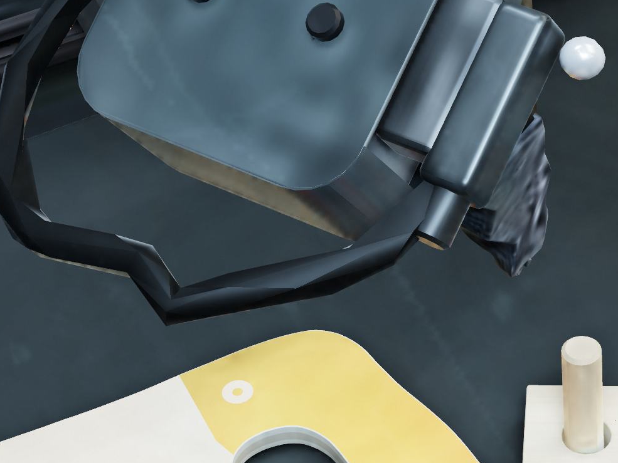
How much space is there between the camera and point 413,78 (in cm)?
38.7

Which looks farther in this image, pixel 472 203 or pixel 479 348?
pixel 479 348

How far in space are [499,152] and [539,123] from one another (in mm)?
161

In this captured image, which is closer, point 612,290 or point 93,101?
point 93,101

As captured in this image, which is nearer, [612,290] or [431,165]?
[431,165]

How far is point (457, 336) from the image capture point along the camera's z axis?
66.0 centimetres

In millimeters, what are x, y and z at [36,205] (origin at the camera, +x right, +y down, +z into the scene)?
(-37, -4, 398)

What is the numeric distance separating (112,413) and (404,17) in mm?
273

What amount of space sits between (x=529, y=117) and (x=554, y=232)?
14.1cm

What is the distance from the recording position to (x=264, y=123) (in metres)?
0.39

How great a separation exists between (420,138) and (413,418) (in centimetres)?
25.6

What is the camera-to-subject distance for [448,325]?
663mm

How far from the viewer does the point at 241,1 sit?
39.6cm

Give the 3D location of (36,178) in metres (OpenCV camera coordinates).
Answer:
(-0.066, -0.013, 0.710)

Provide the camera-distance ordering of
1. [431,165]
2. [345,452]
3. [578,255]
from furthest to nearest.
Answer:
1. [578,255]
2. [345,452]
3. [431,165]

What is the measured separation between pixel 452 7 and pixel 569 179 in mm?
309

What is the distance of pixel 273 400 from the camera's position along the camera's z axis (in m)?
0.64

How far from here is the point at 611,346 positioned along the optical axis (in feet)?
2.15

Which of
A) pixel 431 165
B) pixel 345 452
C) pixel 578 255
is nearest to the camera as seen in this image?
pixel 431 165

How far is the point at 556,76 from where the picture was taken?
0.72 metres

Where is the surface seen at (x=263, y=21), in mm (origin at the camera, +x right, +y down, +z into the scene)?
(-6, -28, 394)

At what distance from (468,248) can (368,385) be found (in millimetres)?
53

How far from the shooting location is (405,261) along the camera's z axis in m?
0.68
